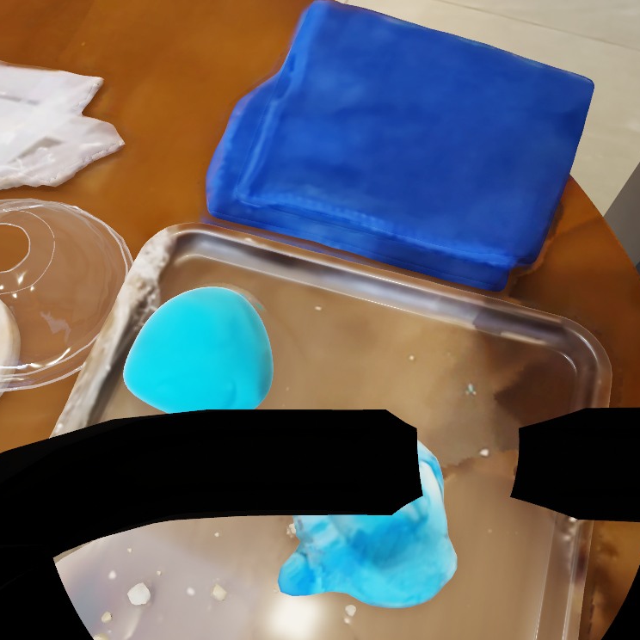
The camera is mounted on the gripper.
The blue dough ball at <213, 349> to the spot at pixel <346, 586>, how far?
distance from the blue dough ball at <213, 349> to the spot at pixel <346, 586> is roughly 97 millimeters
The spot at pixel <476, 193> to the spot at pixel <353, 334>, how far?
distance from the spot at pixel <476, 193> to the spot at pixel <353, 334> is roughly 88 millimeters
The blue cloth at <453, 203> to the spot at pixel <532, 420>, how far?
distance from the blue cloth at <453, 203> to the spot at pixel <532, 420> is roughly 103 millimeters
